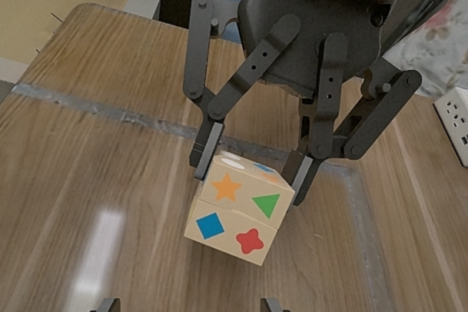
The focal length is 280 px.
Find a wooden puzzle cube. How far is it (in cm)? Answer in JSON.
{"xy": [248, 199], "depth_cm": 15.6}
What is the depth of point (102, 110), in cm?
35.6
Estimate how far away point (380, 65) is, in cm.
16.1
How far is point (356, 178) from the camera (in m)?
0.383
